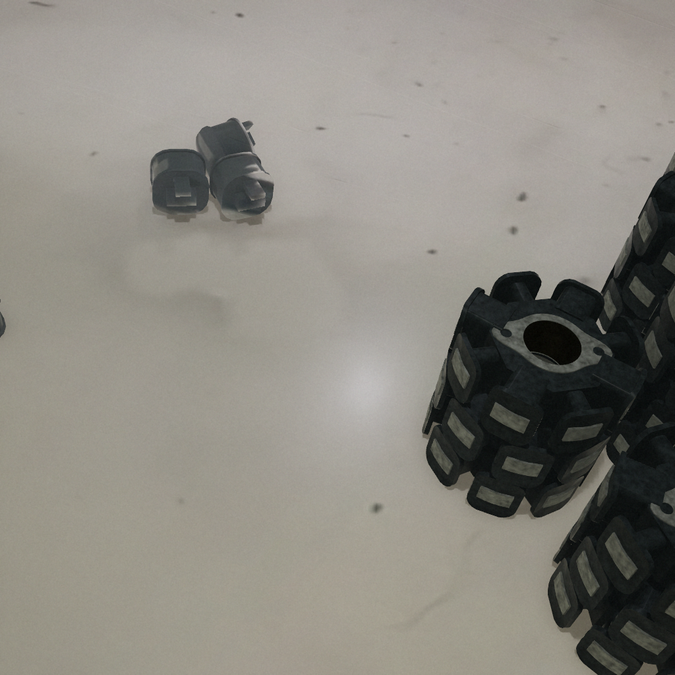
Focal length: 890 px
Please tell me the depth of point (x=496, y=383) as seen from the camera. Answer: 36.8 cm
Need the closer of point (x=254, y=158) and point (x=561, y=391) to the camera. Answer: point (x=561, y=391)
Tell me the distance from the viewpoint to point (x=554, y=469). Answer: 38.3 cm
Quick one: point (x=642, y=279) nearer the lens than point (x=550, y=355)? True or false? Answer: false
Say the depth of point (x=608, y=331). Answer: 39.1 cm
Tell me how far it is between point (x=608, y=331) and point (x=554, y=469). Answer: 6.5 cm
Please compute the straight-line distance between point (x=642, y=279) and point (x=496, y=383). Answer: 13.0 cm
